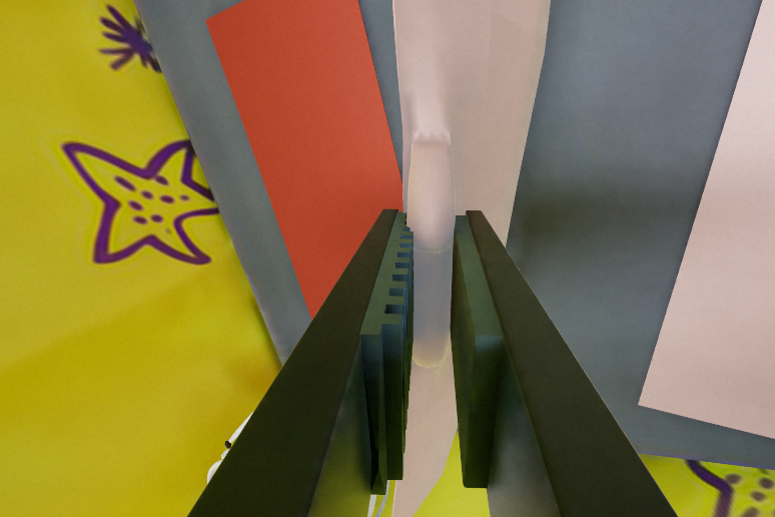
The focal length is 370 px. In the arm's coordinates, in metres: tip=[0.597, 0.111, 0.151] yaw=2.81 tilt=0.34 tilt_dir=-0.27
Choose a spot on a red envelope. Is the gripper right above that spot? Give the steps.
Red envelope: at (321, 58)
Going straight down, the gripper lands at: (514, 164)
Error right in the image ~ -0.118 m
Error up in the image ~ 0.053 m
Image right, in the arm's axes = (cos(yaw), sin(yaw)) = (cos(2.81), sin(2.81)) = (-0.946, 0.326)
Image up, in the arm's axes = (-sin(yaw), cos(yaw)) = (-0.326, -0.946)
Move = error right * image right + error up * image up = -0.118 * (-0.946, 0.326) + 0.053 * (-0.326, -0.946) = (0.094, -0.089) m
Target = tip + move = (0.597, 0.111) + (0.094, -0.089) = (0.691, 0.022) m
Length of the move = sqrt(0.094**2 + (-0.089)**2) = 0.129 m
Lined up (within 0.02 m)? 0.129 >= 0.02, so no
